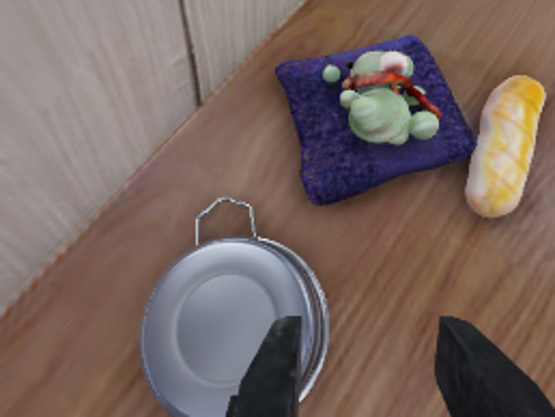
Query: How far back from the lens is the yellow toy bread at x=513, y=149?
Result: Approx. 21.4 cm.
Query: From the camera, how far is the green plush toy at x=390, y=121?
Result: Approx. 21.3 cm.
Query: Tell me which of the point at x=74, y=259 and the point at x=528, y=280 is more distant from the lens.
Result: The point at x=74, y=259.
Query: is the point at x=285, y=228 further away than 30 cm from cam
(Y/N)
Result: N.
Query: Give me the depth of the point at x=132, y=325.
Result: Approx. 24.8 cm.
